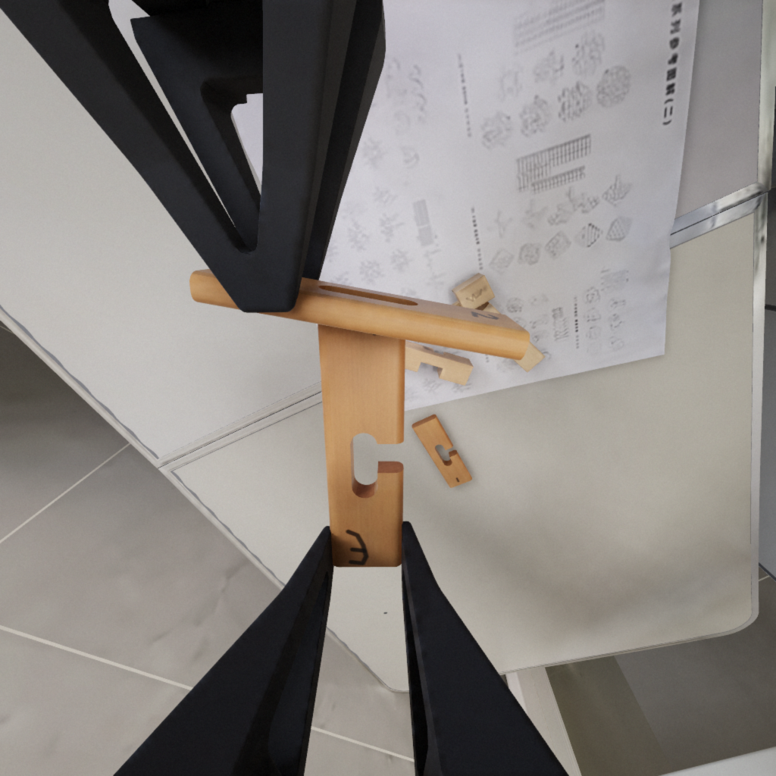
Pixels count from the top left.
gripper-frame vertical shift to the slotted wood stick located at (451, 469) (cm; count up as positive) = -12.3
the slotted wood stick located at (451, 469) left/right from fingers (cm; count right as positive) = 7.7
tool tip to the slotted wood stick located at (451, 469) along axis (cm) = 17.1
